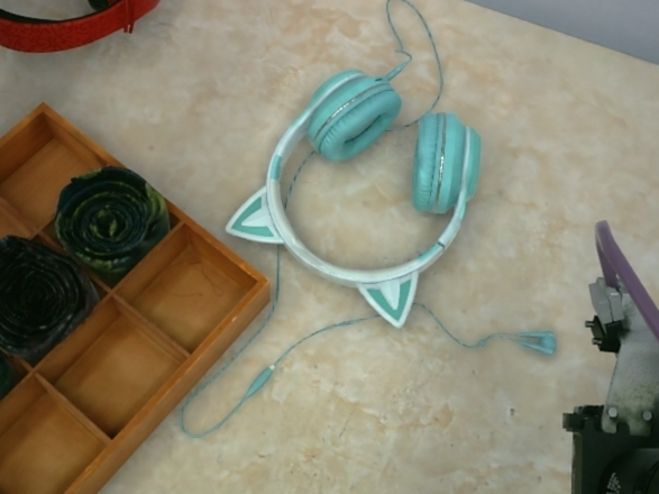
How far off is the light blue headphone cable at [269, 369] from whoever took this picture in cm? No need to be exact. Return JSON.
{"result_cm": 72}

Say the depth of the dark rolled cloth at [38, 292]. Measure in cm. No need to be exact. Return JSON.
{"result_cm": 67}

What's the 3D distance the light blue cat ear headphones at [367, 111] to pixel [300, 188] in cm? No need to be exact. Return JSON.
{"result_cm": 10}

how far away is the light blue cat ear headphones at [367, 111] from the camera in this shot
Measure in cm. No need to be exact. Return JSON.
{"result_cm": 74}

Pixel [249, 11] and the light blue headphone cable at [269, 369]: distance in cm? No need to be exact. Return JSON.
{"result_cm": 38}

